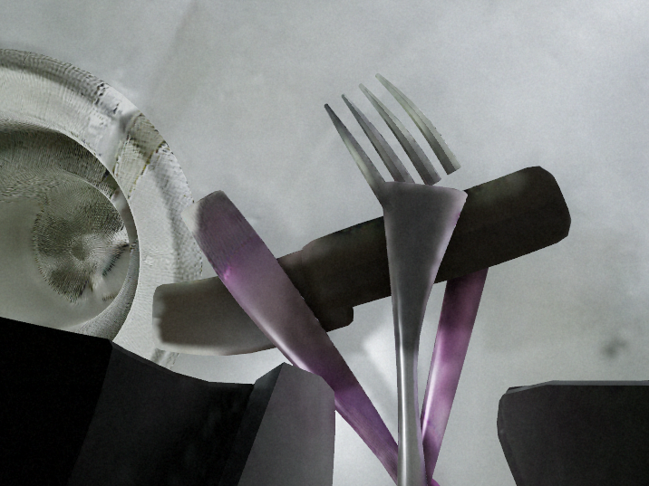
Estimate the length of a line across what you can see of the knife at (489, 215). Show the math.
Physical span ~ 2.1 cm
Edges: (478, 184), (506, 261)
Span in the image = sqrt((506 - 478)**2 + (261 - 184)**2) = 82 px
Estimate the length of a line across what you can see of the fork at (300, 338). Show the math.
Physical span ~ 1.2 cm
Edges: (281, 353), (320, 324)
Span in the image = sqrt((320 - 281)**2 + (353 - 324)**2) = 49 px
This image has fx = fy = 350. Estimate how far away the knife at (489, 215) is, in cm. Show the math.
Depth = focal length * physical span / span in the image = 350 * 2.1 / 82 = 9.0 cm
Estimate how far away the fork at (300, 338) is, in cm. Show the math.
Depth = focal length * physical span / span in the image = 350 * 1.2 / 49 = 8.6 cm
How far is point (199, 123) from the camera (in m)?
0.105
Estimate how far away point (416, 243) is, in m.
0.086
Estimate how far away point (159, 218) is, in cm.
10.5
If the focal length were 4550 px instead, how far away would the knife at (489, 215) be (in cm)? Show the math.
Depth = focal length * physical span / span in the image = 4550 * 2.1 / 82 = 116.5 cm
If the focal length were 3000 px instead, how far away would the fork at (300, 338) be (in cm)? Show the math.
Depth = focal length * physical span / span in the image = 3000 * 1.2 / 49 = 73.5 cm
